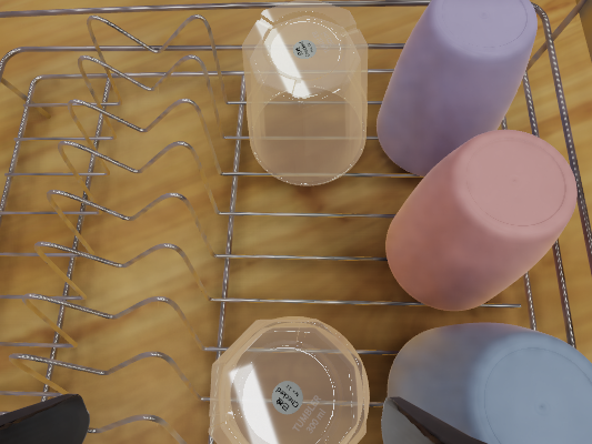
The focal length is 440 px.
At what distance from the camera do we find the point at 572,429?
0.512ft

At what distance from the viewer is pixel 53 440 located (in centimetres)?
10.4

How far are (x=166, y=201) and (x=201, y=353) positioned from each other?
0.388 feet

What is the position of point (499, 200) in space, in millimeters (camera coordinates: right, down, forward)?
(85, -9, 186)

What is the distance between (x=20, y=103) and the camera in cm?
38.0

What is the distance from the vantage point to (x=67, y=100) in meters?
0.379

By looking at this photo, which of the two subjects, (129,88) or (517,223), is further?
(129,88)

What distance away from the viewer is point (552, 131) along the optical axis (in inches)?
13.57

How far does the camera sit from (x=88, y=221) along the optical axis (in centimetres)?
34.0

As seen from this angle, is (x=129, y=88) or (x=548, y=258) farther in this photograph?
(x=129, y=88)

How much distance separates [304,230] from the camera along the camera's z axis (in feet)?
1.078

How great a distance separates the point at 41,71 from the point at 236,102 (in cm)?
19.2

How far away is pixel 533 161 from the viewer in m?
0.191

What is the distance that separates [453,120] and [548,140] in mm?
144

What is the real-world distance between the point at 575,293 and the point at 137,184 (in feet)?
1.080

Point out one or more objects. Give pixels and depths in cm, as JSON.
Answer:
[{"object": "pink cup", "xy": [459, 252], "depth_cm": 20.3}, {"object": "clear cup", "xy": [301, 68], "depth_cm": 23.5}, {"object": "silver wire dish rack", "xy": [184, 7], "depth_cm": 29.8}]

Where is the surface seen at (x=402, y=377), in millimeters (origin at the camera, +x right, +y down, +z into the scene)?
(55, 81, 230)

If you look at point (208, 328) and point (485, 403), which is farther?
point (208, 328)
